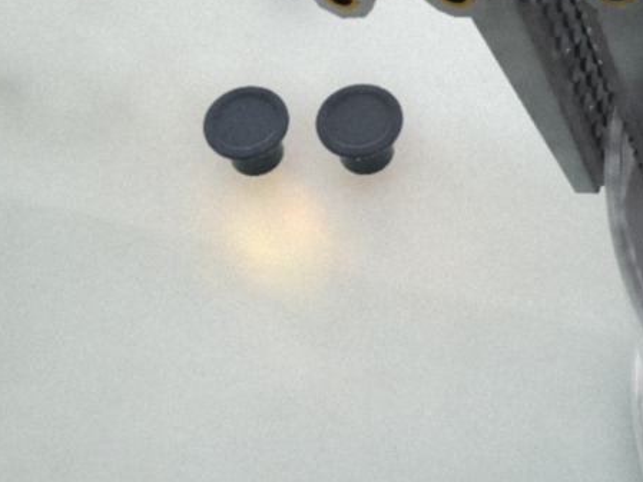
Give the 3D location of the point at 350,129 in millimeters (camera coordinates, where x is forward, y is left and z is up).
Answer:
(381, -8, 31)

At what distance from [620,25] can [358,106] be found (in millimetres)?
177

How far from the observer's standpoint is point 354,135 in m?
0.380

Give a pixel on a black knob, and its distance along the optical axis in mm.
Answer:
[229,126], 388 mm

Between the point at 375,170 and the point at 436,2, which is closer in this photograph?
the point at 436,2

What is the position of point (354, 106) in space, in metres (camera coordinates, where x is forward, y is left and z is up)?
(0.385, -0.009, 0.038)

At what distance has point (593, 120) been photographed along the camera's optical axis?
0.793 feet

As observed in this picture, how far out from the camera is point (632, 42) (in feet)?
0.702

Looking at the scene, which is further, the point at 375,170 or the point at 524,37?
the point at 375,170

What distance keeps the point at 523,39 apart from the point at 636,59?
0.061ft

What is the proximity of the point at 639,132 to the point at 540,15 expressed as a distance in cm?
3.1

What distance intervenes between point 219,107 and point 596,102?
166 millimetres

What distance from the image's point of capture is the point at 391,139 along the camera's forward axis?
1.235 ft

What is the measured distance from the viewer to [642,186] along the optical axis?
265 mm

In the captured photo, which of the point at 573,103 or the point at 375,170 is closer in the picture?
the point at 573,103

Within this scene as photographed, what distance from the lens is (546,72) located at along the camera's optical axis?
9.00 inches

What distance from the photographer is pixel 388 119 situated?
1.249ft

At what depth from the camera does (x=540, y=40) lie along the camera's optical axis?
223 mm
